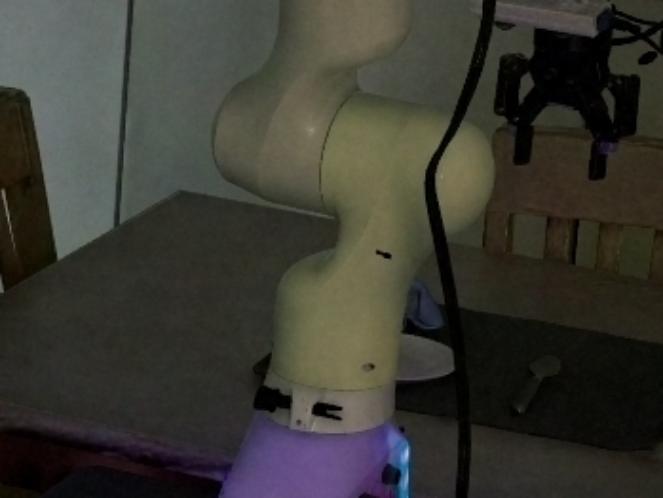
- Is point (x=202, y=234) set back farther from the camera than point (x=441, y=449)? Format: JSON
- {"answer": true}
- Find the depth of the spoon at (x=525, y=396). I need it in m. Format: JSON
- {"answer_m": 3.62}
- Is point (x=69, y=324) nearer the camera than point (x=236, y=495), or is it the reverse? Format: JSON
- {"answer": "point (x=236, y=495)"}
- Which of the two, point (x=113, y=270) or point (x=462, y=14), is further from the camera? Format: JSON
- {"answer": "point (x=462, y=14)"}
- For this image, is point (x=521, y=329) less than 2 m away from the camera? Format: JSON
- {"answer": false}
- Checking: how far is the spoon at (x=525, y=396) from point (x=462, y=14)? I need it in m. Format: JSON
- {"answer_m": 1.84}
- how far between point (x=202, y=234) and point (x=69, y=324)
I need it in m. Format: JSON
- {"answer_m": 0.36}
